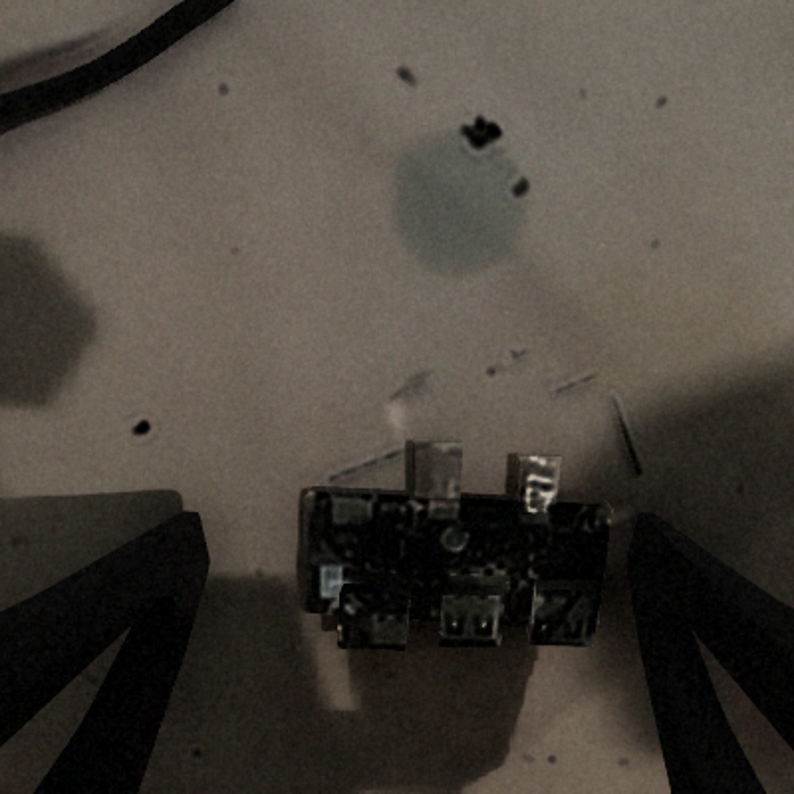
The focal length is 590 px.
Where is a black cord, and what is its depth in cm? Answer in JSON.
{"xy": [6, 110], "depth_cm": 10.5}
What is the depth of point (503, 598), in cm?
12.1
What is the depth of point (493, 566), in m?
0.124
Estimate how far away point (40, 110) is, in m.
0.107
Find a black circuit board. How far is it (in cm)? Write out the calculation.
Location: (417, 532)
Edge pixels: (303, 545), (607, 545)
Apparent span = 607 - 303 = 304 px
Real span ≈ 6.4 cm
Distance from the camera = focal length * real span / apparent span = 590 * 6.4 / 304 = 12.4 cm
